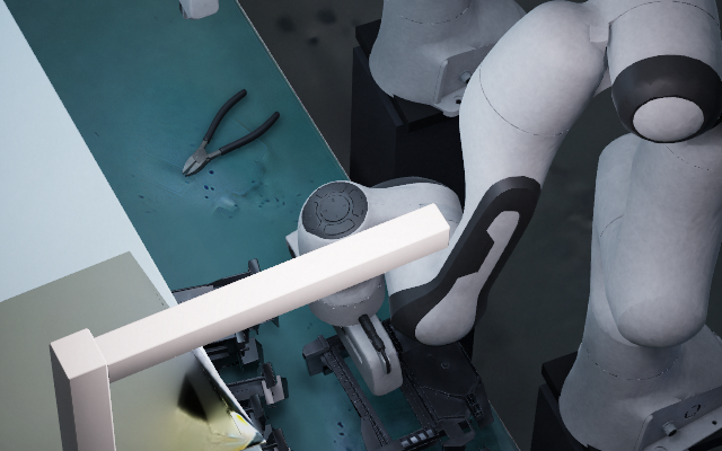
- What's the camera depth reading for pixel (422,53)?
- 3.36 meters
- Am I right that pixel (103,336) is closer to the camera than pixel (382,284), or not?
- yep
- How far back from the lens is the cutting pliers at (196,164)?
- 3.37 meters
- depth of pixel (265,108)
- 3.43 meters
